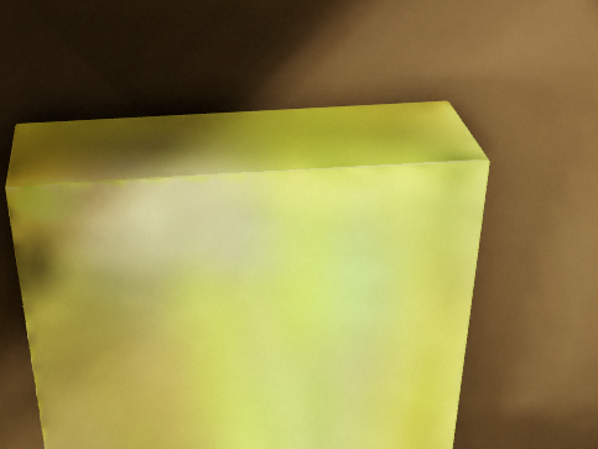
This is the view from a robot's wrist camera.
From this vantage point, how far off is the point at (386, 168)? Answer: 3.3 inches, roughly.
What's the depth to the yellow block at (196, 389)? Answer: Approximately 3.7 inches.
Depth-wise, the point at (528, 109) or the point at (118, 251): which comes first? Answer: Pretty sure it's the point at (118, 251).
